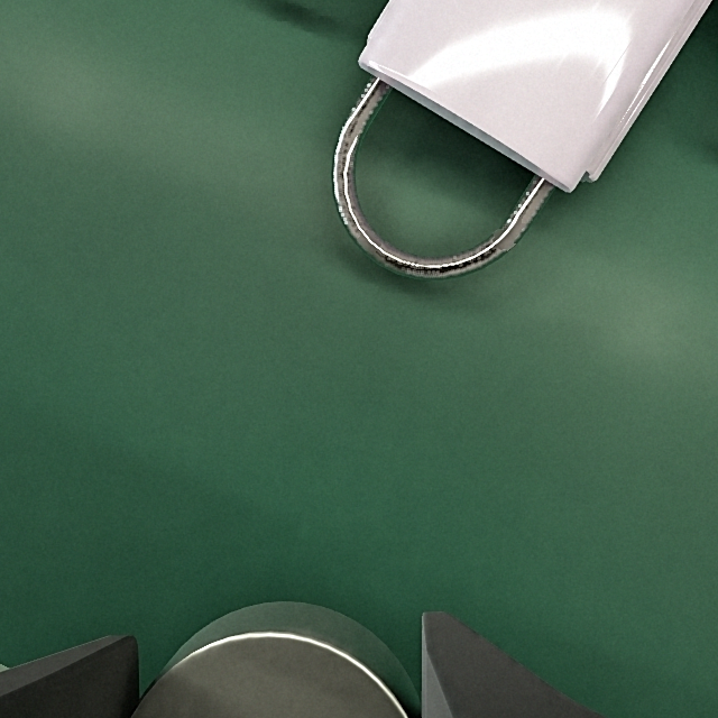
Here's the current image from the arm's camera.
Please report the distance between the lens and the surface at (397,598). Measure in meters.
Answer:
The camera is 0.11 meters from the surface at (397,598).
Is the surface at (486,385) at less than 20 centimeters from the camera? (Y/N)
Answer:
Y
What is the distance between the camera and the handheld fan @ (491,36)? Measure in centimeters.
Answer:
It's roughly 9 centimeters from the lens.
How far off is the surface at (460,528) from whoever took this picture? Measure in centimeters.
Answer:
It's about 11 centimeters away.
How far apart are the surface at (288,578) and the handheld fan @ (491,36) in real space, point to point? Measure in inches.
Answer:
About 3 inches.
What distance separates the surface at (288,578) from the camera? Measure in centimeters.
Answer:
Maybe 12 centimeters.
